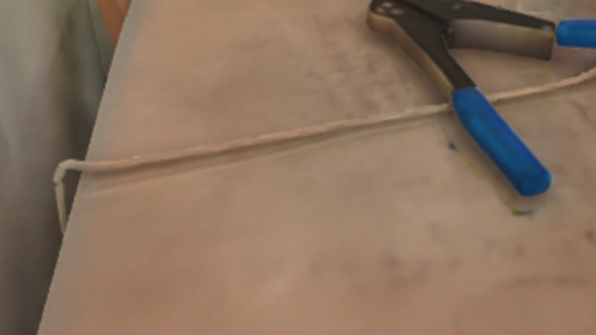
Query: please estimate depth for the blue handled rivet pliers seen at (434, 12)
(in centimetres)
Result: 61.1
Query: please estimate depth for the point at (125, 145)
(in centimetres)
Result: 53.7
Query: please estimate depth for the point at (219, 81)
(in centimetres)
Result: 59.4
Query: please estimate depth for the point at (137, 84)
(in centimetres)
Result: 59.5
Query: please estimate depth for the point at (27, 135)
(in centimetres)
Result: 117.3
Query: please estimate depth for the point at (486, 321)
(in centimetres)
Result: 40.7
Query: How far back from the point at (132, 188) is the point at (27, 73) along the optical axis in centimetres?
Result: 70.5
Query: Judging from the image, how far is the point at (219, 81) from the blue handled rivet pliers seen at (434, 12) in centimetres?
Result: 17.4
